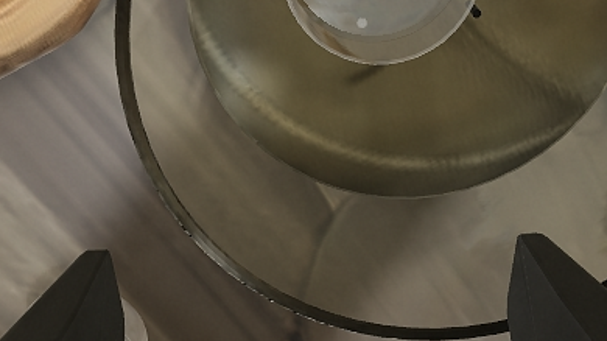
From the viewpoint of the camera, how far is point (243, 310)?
0.845 feet

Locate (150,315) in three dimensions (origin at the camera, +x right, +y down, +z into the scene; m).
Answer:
(-0.044, 0.041, 0.257)

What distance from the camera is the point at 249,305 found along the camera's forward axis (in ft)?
0.843

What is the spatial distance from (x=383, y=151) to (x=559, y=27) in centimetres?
4.5

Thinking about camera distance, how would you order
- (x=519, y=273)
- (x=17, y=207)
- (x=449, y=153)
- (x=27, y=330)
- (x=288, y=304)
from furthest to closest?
(x=17, y=207) > (x=449, y=153) > (x=288, y=304) > (x=519, y=273) > (x=27, y=330)

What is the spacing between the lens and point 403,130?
0.630ft

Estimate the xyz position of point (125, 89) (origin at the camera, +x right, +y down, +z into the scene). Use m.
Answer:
(-0.028, -0.013, 0.141)

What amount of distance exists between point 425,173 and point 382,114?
0.057ft

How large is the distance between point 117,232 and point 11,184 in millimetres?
31

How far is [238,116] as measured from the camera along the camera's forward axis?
19.0cm

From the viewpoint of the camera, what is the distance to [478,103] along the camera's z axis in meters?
0.190

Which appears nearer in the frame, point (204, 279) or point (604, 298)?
point (604, 298)

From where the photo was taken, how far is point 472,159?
195mm

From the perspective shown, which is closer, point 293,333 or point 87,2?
point 87,2

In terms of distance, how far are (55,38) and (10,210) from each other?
0.055 meters

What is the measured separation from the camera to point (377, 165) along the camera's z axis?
0.195 m

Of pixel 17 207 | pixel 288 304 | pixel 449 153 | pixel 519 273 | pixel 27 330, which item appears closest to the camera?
pixel 27 330

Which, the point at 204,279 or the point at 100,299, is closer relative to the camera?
the point at 100,299

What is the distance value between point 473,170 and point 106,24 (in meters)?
0.097

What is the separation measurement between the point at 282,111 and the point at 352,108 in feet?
0.049

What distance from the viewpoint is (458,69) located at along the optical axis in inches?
7.34

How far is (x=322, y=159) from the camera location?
0.638 feet

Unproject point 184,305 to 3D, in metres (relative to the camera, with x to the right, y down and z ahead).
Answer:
(-0.034, 0.039, 0.256)
